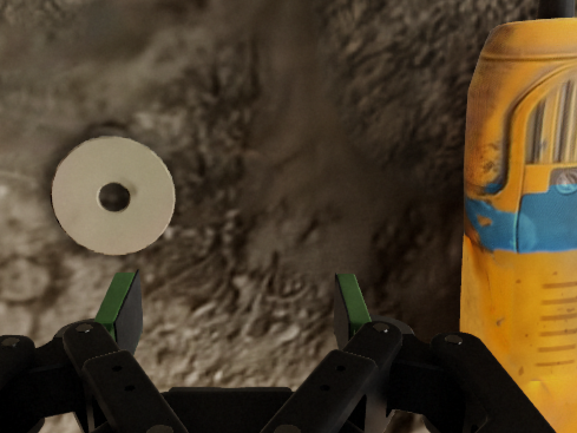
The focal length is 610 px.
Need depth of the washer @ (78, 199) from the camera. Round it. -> The depth is 30 centimeters.
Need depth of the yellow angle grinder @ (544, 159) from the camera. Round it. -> The depth is 27 centimeters.
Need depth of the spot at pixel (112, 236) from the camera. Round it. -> The depth is 31 centimeters.
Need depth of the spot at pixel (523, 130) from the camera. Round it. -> The depth is 27 centimeters.
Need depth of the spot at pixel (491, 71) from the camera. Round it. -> The depth is 28 centimeters.
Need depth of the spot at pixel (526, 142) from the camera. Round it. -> The depth is 27 centimeters.
